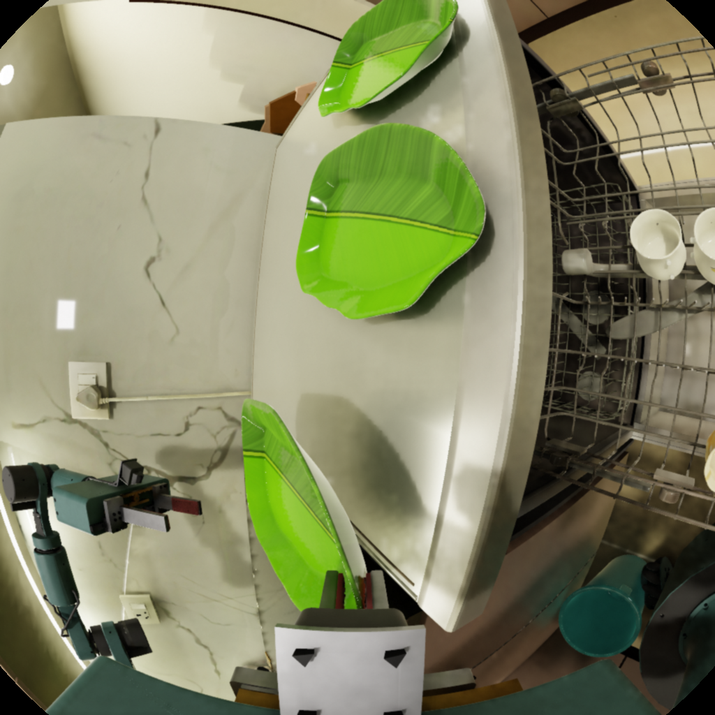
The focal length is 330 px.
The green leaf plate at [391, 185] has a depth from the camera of 21 cm.
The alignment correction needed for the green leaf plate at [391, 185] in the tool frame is 3 cm to the right and 23 cm up.
